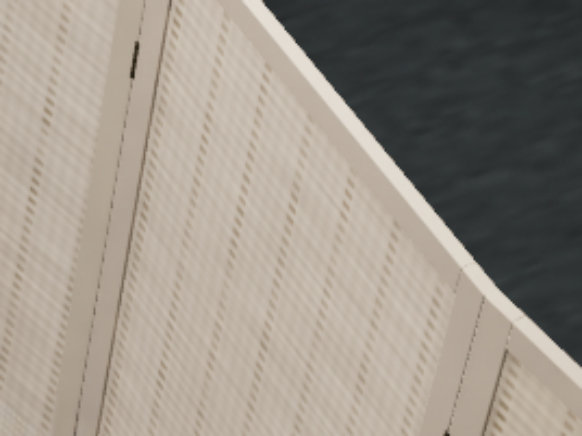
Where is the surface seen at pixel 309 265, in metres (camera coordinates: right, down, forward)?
(0.016, 0.042, 3.871)

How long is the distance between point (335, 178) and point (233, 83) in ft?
0.528

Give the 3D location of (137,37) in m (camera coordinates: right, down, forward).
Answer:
(-0.138, -0.163, 4.007)

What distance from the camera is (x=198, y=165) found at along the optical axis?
399.3 cm

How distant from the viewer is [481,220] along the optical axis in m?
6.052

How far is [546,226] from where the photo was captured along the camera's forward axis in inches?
238.64

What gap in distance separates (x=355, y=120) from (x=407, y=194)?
91 mm

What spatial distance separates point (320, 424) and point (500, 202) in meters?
2.156

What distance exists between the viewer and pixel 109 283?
4.223 meters

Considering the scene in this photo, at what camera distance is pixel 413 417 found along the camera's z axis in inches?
149.46

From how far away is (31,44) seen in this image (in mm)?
4147

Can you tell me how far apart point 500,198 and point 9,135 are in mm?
1923

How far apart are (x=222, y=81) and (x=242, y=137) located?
0.052 m

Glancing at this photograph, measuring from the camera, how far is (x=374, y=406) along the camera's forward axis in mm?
3851

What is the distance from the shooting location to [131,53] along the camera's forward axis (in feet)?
13.207

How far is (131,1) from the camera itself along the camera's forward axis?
3.988 meters

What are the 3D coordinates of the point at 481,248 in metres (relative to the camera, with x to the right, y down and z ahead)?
(0.257, 0.041, 6.016)
